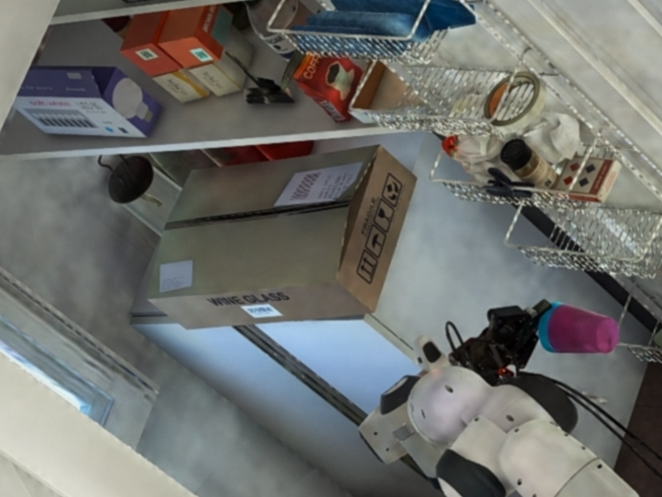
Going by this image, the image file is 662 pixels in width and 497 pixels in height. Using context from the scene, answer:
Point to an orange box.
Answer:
[202, 27]

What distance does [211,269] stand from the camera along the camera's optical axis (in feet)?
16.997

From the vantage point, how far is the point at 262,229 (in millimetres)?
5133

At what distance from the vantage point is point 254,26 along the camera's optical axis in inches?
186.04

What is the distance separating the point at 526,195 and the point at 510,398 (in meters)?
0.360

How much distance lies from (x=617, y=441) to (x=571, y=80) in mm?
1692

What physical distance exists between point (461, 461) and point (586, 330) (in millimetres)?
567

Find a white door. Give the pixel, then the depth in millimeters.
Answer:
(584, 16), 3816 millimeters

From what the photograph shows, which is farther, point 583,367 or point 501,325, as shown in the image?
point 583,367

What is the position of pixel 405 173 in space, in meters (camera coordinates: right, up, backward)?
(0.134, 0.135, -5.132)

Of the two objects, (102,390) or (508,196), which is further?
(102,390)

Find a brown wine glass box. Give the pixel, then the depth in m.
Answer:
[340,214], 5.011 m

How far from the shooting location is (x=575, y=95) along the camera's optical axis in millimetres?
4065

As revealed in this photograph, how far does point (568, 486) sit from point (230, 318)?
5.085 ft

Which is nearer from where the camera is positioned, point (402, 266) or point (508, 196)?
point (508, 196)

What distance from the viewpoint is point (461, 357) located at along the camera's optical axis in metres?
4.404

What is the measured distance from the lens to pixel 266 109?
4814mm

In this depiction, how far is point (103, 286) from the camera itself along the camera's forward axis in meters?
5.432

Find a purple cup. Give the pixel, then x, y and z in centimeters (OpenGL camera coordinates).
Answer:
[554, 330], at (34.4, -12.7, -441.8)

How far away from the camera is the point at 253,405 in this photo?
5.644 m

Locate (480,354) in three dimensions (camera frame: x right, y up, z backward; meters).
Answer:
(0.229, -0.162, -4.392)

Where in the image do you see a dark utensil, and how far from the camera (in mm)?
[251, 95], 4820 mm
